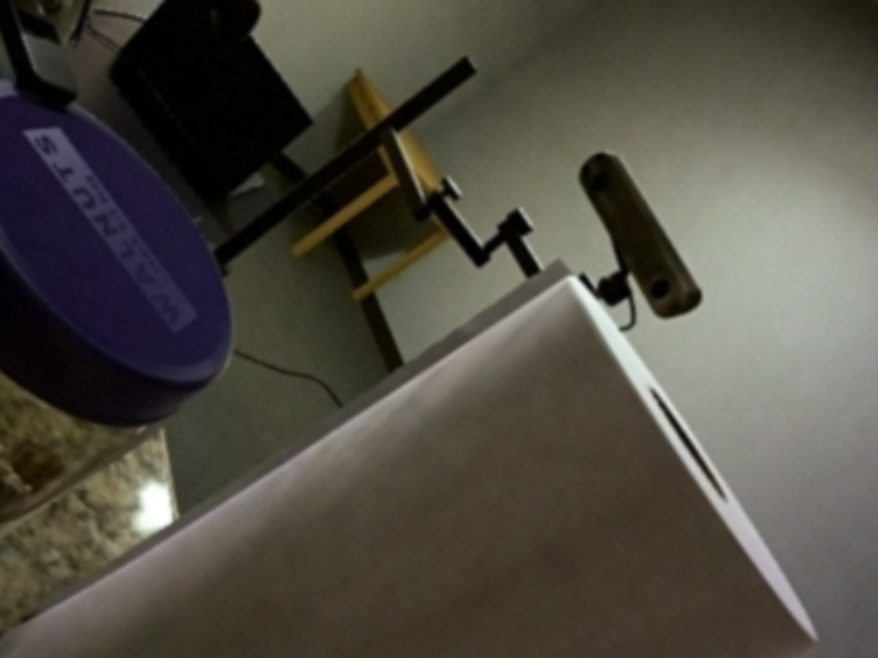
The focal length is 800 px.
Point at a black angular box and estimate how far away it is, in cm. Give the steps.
Location: (210, 88)
Endpoints: (157, 8), (270, 159)
Span in the image = √((270 - 157)² + (159 - 8)²) = 189 px
Actual span ≈ 33.8 cm
Distance from the camera = focal length · actual span / span in the image = 800 · 33.8 / 189 = 143.1 cm
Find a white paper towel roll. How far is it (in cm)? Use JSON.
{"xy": [333, 590], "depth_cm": 23.2}
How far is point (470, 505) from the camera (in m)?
0.217
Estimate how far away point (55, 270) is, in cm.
21.2
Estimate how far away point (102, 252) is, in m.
0.237
